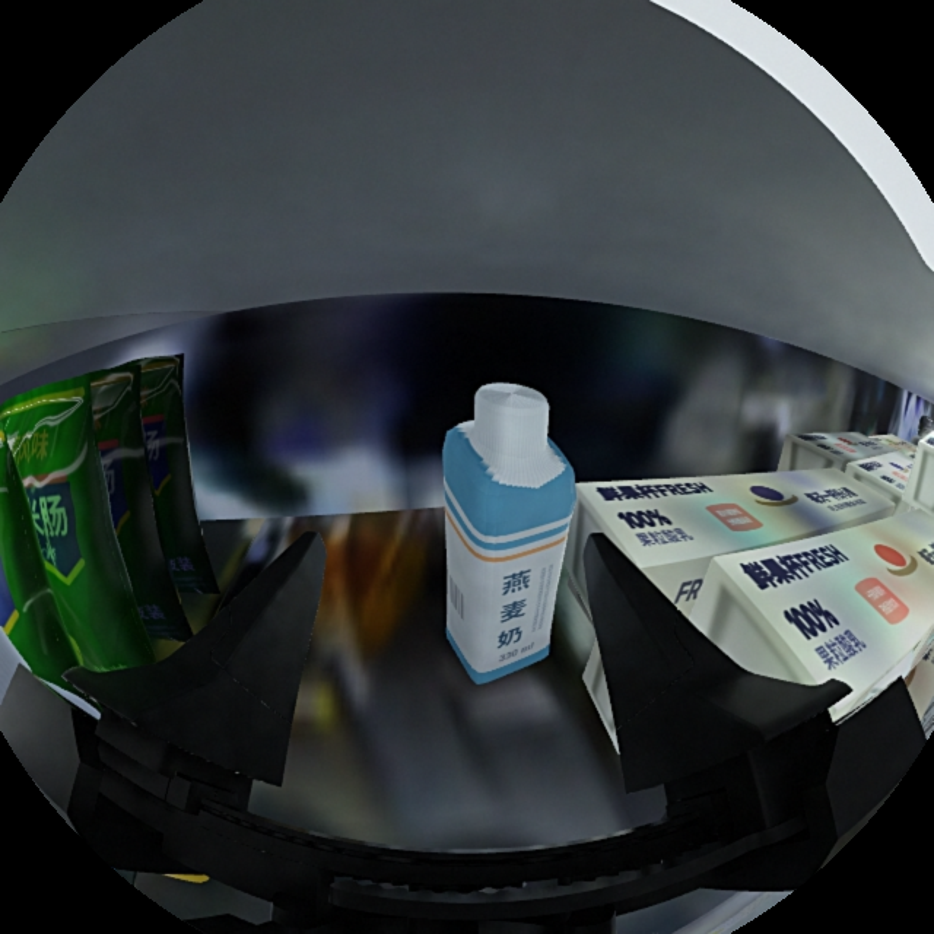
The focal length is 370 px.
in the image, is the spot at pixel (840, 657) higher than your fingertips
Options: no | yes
no
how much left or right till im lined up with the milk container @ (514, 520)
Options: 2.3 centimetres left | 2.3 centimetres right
2.3 centimetres right
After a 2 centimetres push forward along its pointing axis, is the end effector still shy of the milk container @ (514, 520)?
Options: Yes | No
Yes
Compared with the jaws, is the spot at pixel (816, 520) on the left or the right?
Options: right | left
right
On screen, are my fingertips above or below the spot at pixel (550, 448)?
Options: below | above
below
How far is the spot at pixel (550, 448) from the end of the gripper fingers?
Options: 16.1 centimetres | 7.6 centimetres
7.6 centimetres
